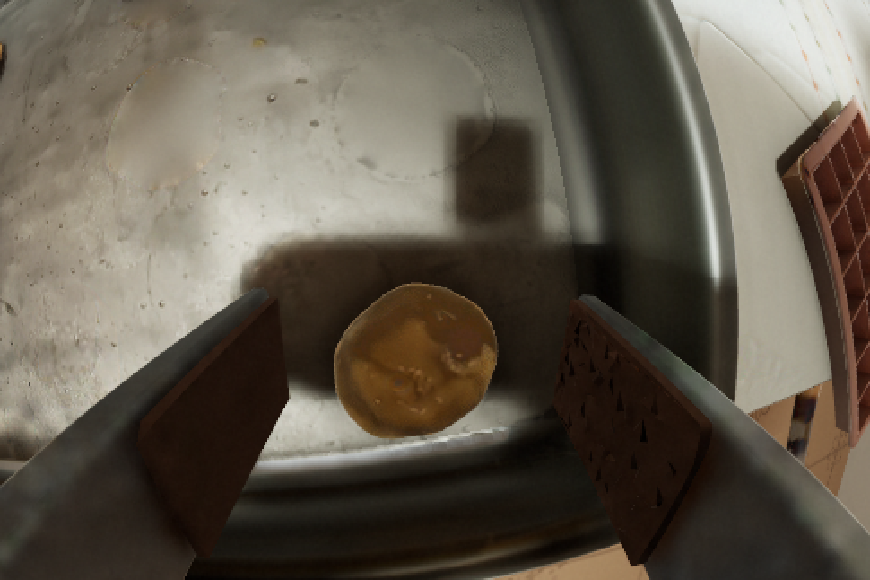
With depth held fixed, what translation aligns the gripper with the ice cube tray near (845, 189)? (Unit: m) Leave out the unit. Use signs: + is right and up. (0.235, 0.062)
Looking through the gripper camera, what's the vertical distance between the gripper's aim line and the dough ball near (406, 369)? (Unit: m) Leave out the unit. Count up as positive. -0.009
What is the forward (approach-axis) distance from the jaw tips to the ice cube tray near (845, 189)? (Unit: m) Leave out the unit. 0.065
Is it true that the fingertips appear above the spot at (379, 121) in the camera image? no
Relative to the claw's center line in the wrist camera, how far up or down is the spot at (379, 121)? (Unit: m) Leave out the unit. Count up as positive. 0.054
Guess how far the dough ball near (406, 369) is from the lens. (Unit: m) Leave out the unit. 0.098
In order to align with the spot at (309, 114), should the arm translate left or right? left
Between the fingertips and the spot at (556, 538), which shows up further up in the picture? the fingertips
